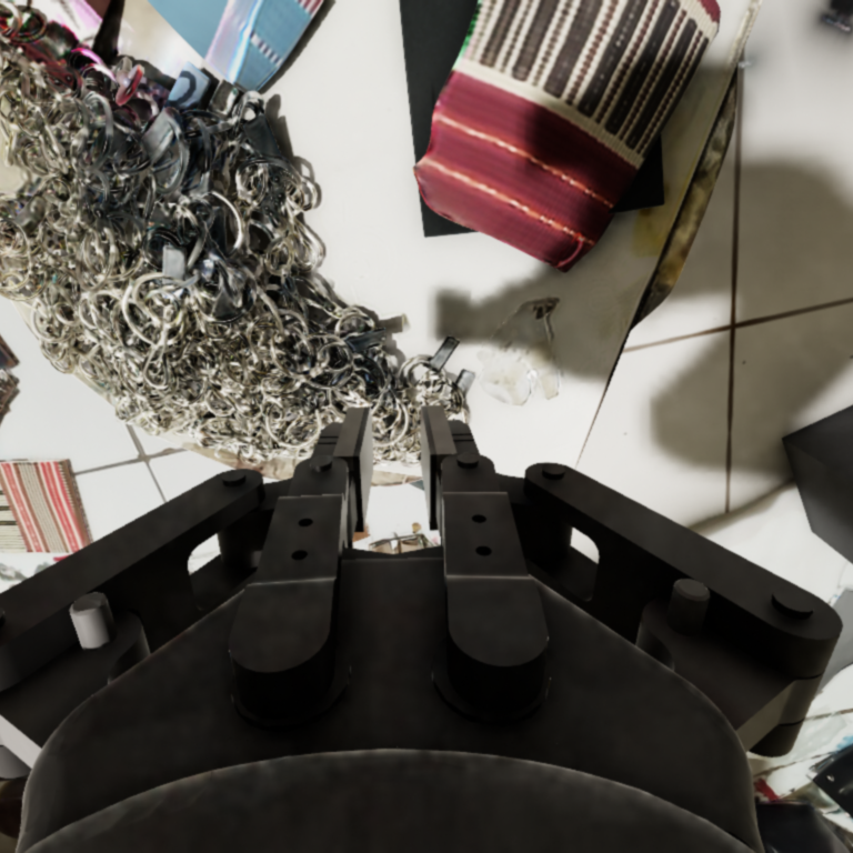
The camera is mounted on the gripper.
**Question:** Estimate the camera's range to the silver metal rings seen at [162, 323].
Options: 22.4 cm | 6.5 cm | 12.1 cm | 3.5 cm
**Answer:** 22.4 cm

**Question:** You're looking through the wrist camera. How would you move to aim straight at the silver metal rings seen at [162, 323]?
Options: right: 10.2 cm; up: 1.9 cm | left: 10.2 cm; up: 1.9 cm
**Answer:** left: 10.2 cm; up: 1.9 cm

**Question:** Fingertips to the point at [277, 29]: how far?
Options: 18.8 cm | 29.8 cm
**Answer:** 18.8 cm

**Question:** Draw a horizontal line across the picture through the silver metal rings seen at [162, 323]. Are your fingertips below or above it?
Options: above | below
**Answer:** below

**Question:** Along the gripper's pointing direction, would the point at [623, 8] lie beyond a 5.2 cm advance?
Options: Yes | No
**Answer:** Yes

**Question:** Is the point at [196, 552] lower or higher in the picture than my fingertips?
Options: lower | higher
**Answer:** lower

